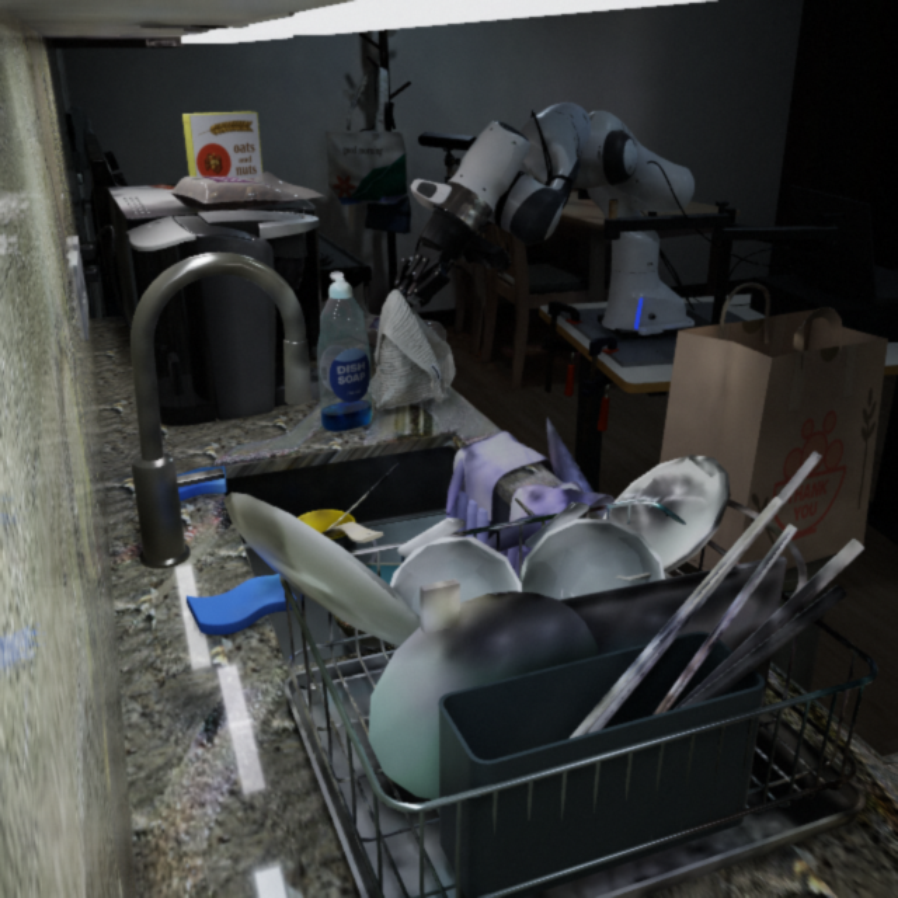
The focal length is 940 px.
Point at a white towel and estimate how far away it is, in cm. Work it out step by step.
Pixel: (414, 362)
Edges: (401, 293), (415, 402)
Size in the image = √((415 − 401)² + (402 − 293)²) = 110 px
Actual size ≈ 18.7 cm
Distance = focal length × actual size ÷ size in the image = 940 × 18.7 ÷ 110 = 159.8 cm
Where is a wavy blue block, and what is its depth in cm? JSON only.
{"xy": [244, 602], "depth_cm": 98.9}
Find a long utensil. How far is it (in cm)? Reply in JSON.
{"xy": [808, 592], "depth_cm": 65.0}
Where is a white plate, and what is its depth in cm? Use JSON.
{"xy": [390, 615], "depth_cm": 67.8}
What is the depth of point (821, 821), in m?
0.701
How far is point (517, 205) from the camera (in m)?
1.550
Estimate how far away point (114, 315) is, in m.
2.146
